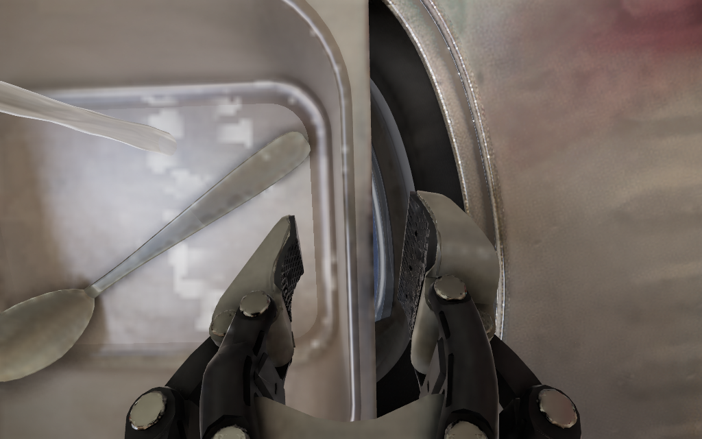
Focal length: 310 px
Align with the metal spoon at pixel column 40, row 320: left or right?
Left

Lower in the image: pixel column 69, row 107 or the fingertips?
The fingertips

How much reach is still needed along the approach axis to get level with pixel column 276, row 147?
Around 97 millimeters

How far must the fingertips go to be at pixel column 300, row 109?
Around 123 millimeters

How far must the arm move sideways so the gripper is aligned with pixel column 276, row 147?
Left: 52 millimeters

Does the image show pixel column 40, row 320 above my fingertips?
No

